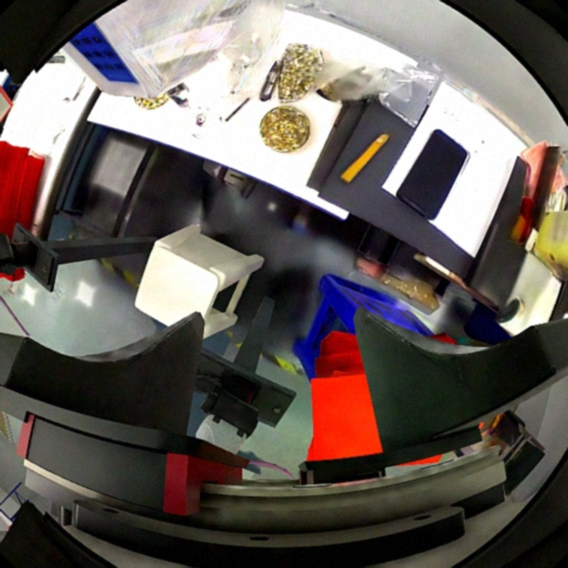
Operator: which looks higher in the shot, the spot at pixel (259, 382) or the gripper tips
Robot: the gripper tips
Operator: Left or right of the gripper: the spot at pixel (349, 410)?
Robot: right
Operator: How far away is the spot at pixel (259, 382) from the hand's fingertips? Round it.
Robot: approx. 39 cm
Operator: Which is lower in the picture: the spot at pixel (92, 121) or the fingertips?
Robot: the fingertips
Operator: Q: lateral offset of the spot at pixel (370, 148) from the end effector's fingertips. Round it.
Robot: 16 cm to the right
